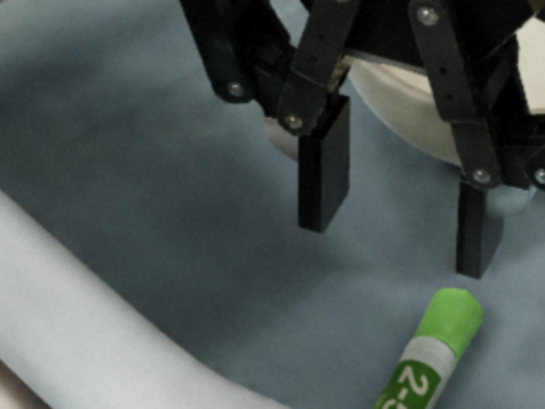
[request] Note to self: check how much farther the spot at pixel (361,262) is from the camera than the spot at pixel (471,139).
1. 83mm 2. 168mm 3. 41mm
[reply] 2.
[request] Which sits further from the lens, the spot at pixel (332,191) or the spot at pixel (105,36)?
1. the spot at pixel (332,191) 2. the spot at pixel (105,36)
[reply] 2.
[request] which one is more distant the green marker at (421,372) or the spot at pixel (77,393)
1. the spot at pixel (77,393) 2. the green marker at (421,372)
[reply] 2.
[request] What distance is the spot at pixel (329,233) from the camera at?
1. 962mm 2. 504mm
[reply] 1.
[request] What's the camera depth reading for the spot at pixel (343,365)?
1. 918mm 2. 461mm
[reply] 1.
